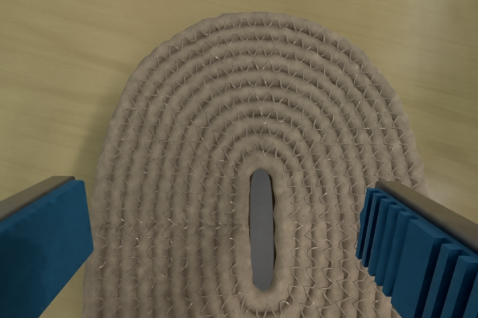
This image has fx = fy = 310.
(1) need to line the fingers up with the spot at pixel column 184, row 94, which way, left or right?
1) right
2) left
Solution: 2) left
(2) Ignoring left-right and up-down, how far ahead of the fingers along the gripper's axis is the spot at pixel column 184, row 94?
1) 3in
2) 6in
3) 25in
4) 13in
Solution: 1) 3in
